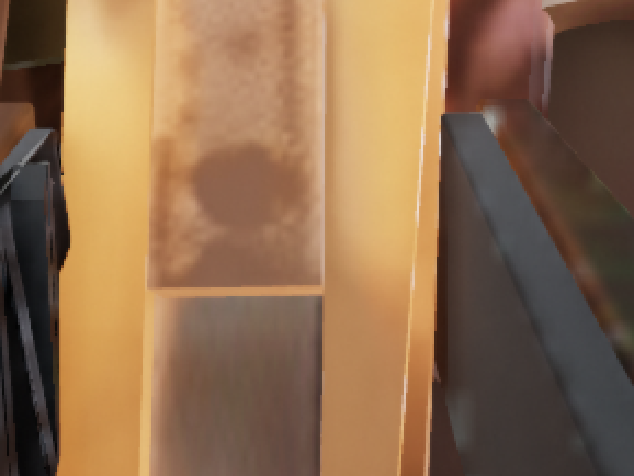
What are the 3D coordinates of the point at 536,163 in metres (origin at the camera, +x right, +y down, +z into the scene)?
(0.014, -0.005, 0.070)

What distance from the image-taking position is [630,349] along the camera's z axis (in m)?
0.049

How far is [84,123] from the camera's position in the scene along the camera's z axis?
8.1 cm

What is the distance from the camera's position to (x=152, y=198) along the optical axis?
0.077 metres

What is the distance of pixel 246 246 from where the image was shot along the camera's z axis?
0.076m

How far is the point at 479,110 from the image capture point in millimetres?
82

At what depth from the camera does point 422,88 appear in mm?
78

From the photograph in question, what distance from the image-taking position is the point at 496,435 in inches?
2.42

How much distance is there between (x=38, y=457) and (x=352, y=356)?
21mm

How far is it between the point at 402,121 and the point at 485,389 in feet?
0.071

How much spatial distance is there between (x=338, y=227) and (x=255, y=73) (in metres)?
0.012

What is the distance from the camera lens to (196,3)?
80 millimetres

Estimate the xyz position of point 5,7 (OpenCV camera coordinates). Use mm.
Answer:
(-43, -32, 154)

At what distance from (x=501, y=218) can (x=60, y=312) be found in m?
0.033

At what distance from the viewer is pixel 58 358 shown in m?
0.076

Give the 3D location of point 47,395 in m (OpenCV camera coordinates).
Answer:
(-0.017, 0.010, 0.072)
